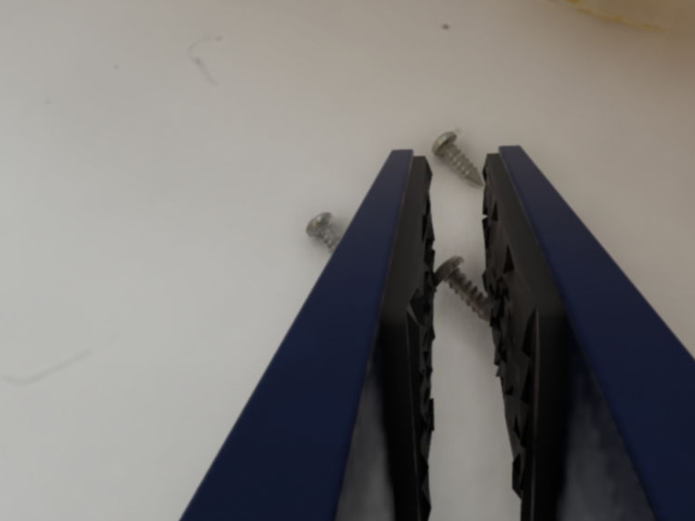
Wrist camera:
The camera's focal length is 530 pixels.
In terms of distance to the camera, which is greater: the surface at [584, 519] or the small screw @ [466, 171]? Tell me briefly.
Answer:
The more distant is the small screw @ [466, 171].
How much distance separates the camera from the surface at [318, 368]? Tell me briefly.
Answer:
Close to 3.5 centimetres.
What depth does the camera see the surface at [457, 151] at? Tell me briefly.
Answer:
The surface at [457, 151] sits about 11.7 centimetres away.
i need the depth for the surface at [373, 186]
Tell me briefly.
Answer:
Its depth is about 6.9 centimetres.
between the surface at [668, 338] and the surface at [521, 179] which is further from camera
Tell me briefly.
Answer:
Farther: the surface at [521, 179]
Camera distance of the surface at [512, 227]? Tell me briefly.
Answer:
Somewhere near 5.4 centimetres.
